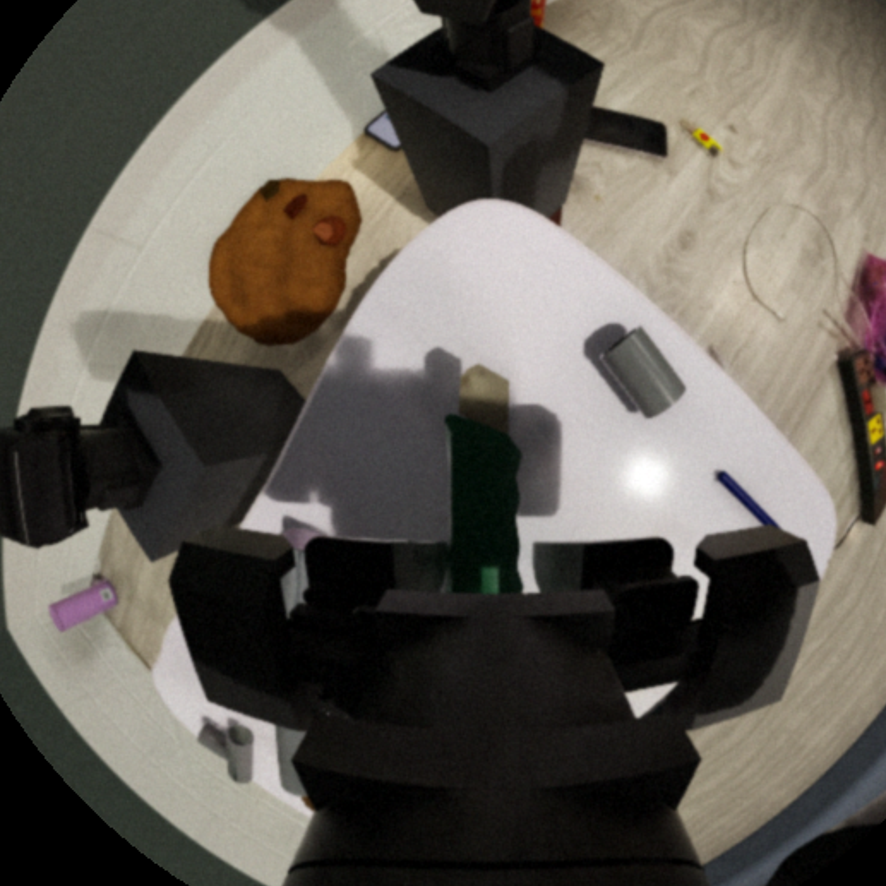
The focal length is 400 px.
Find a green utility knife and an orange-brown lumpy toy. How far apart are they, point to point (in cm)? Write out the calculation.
Green utility knife: pixel (475, 489), depth ≈ 16.3 cm
Orange-brown lumpy toy: pixel (263, 257), depth ≈ 41.8 cm
Gap in the image plane ≈ 35.3 cm
Depth gap = 41.8 - 16.3 = 25.5 cm
Total distance = √(gap in the image plane² + depth gap²) = √(35.3² + 25.5²) = 43.5 cm
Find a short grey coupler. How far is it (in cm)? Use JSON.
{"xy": [658, 381], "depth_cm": 20.5}
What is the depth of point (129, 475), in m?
0.22
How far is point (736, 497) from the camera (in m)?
0.23
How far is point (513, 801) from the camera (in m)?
0.03
